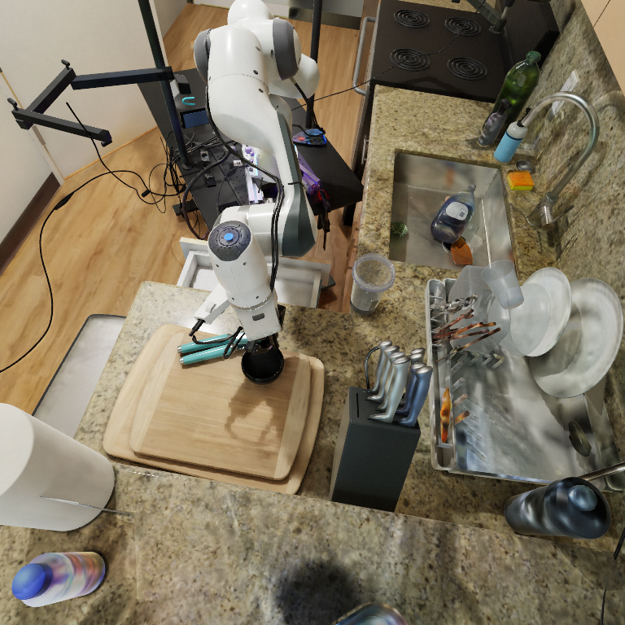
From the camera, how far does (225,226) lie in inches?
24.59

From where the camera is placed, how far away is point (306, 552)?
2.221 ft

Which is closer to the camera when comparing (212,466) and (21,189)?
(212,466)

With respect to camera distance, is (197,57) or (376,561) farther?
(197,57)

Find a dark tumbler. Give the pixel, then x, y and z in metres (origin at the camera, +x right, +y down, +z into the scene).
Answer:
[591,509], at (0.448, 0.316, 0.635)

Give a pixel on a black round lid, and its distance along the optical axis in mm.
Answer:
[262, 369], 897 mm

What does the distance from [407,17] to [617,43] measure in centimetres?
162.0

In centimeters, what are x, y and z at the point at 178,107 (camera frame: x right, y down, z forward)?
(-50.9, -78.1, 150.3)

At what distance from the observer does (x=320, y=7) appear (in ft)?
4.12

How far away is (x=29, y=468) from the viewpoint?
0.47 m

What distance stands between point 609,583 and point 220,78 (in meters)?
1.10

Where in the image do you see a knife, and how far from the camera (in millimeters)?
[394, 391], 666 millimeters

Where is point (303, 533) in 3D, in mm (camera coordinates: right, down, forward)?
(-15, 386, 691)

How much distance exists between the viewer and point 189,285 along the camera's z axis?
1.21 m

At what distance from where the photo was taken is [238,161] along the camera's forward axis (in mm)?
1467

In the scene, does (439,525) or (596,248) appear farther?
(596,248)

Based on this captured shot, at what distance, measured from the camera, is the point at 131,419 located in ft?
2.83

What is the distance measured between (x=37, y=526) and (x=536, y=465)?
0.95 metres

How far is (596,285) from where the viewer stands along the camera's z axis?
83.2 centimetres

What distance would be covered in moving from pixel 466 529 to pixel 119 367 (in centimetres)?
81.2
